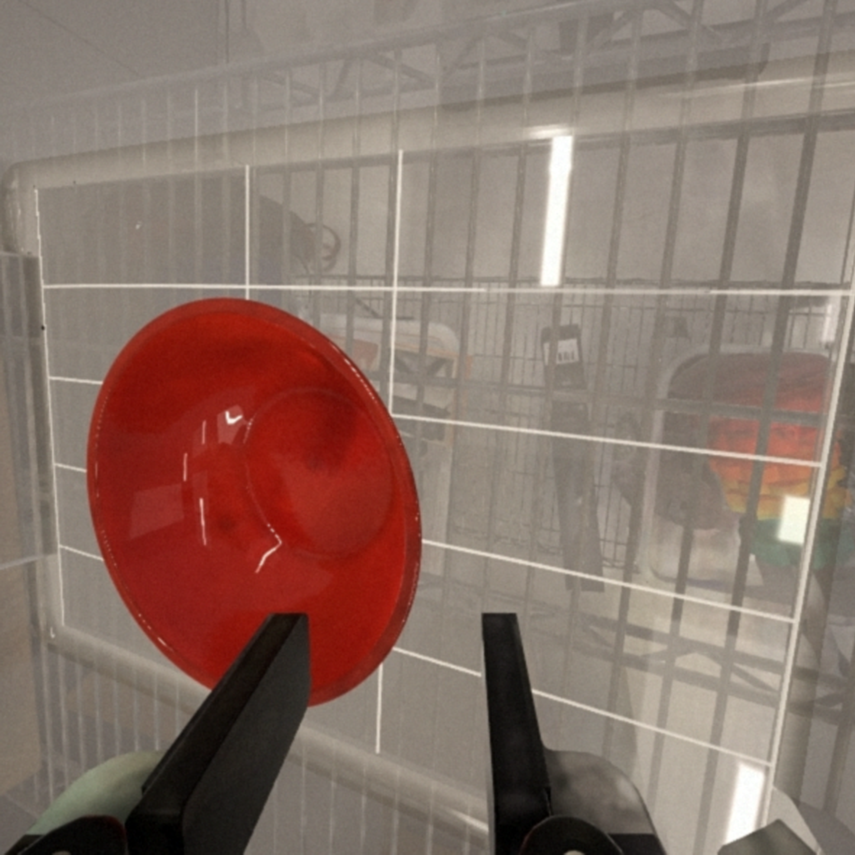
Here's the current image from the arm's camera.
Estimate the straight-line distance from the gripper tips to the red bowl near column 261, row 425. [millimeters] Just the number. 157
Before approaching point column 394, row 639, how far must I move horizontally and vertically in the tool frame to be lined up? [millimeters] 8 left and 32 down
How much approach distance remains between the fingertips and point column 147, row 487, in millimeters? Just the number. 102
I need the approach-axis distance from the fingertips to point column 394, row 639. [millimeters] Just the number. 44
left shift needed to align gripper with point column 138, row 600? yep
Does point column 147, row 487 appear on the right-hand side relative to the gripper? nope
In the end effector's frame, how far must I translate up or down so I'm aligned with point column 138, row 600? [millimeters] 45 down
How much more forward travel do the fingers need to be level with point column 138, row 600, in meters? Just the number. 0.084
